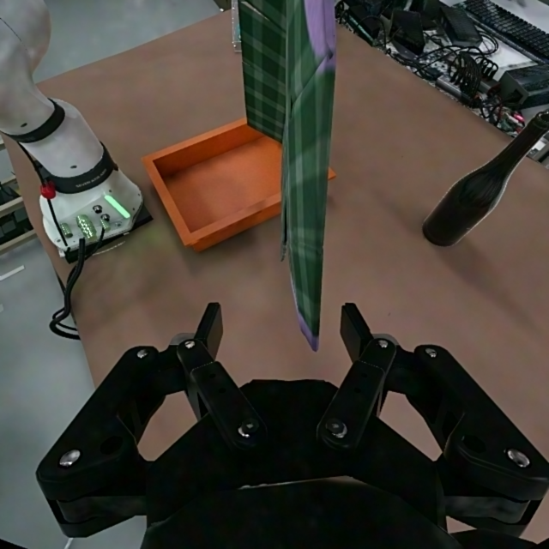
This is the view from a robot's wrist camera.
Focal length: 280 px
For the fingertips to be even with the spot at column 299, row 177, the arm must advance 12 mm.
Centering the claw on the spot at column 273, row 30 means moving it 6 mm left and 231 mm up.
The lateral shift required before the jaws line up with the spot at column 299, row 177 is 10 mm right.
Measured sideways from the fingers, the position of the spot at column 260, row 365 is 32 mm left.
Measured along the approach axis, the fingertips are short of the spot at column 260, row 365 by 278 mm.
